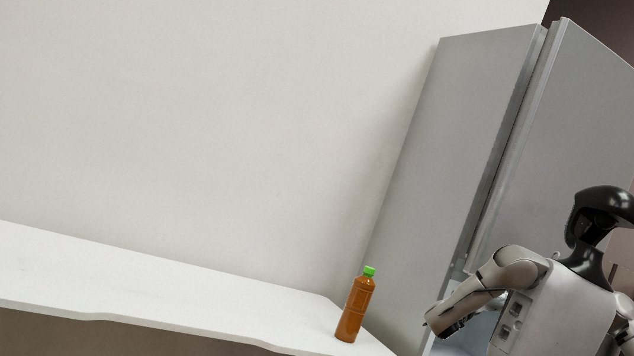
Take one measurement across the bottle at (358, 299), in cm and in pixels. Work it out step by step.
Physical size ≈ 19.4 cm
Edge pixels: (343, 341), (368, 273)
Size in the image = √((368 - 343)² + (341 - 273)²) = 72 px
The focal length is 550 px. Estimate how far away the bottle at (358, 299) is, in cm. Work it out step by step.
Depth = focal length · physical size / size in the image = 550 · 19.4 / 72 = 148.2 cm
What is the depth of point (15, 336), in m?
1.56
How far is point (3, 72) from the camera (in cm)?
139.6
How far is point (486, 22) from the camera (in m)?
2.02
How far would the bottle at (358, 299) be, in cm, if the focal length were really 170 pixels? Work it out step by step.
Depth = focal length · physical size / size in the image = 170 · 19.4 / 72 = 45.8 cm
